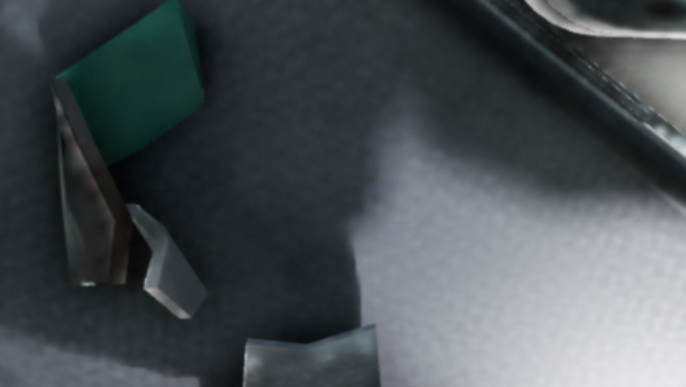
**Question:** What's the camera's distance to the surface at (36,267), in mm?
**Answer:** About 81 mm.

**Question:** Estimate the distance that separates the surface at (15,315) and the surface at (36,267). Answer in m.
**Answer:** ~0.006 m

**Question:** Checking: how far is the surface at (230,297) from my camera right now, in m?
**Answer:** Close to 0.081 m.

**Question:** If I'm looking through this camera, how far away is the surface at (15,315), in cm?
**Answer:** I'd say 8.2 cm.

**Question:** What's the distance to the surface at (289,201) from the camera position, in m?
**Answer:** 0.080 m.

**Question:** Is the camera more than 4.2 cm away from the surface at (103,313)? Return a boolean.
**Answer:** true

